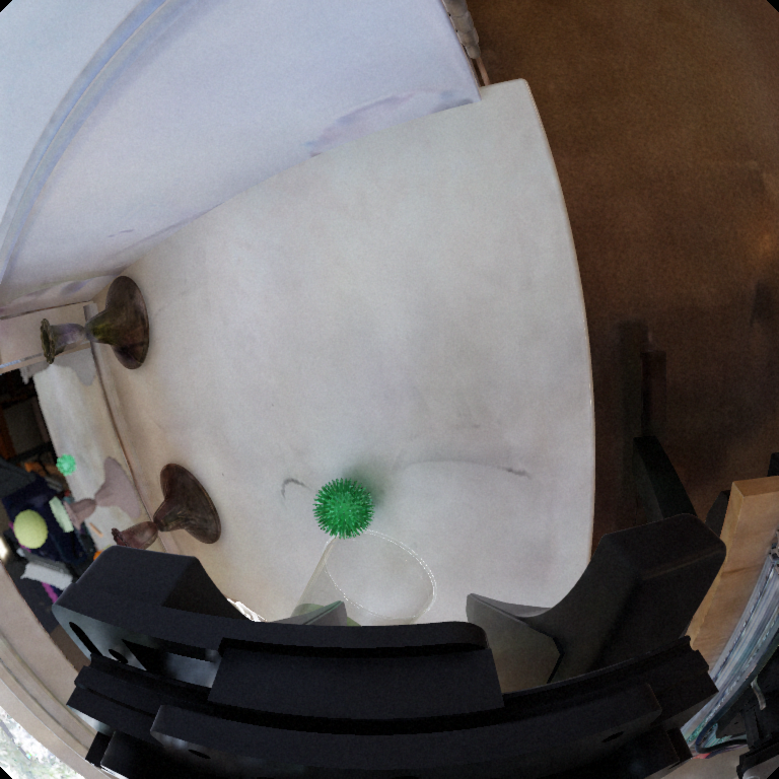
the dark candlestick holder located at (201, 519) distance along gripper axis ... 15.9 centimetres.
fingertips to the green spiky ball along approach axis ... 8.1 centimetres.
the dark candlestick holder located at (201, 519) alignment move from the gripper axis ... Left: 18.9 centimetres / down: 8.7 centimetres.
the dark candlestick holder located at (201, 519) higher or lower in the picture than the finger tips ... Higher.
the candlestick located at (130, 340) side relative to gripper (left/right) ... Left.
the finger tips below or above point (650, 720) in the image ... Above.
